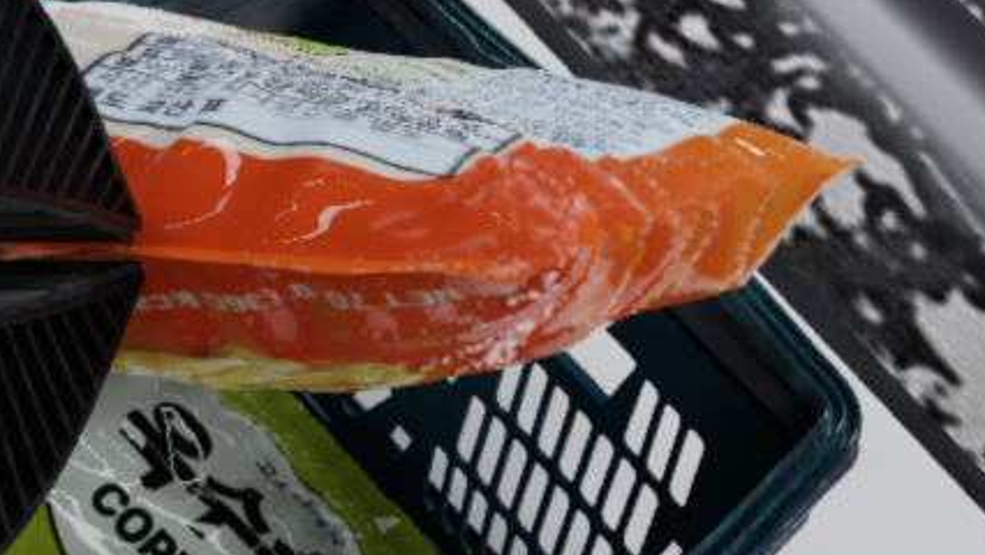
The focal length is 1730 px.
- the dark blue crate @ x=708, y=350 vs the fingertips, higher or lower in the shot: Lower
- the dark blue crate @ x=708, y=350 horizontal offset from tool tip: Right by 5.7 centimetres
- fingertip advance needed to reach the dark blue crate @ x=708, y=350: 27.5 centimetres
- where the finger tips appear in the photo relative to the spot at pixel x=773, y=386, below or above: Above
